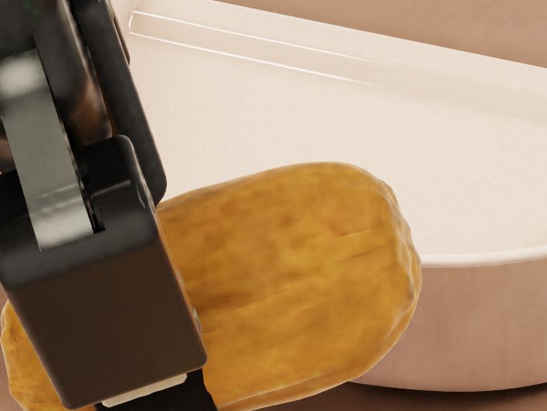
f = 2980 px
the depth at pixel (276, 176)? (Unit: cm)

57.6 cm.

Pixel (27, 109) is how far from the camera? (Unit: cm)

49.5 cm.

Camera-to-pixel (151, 109) range? (Unit: cm)

89.4 cm.

Which is the closer of the two, pixel (42, 51) or pixel (287, 157)?

Pixel (42, 51).

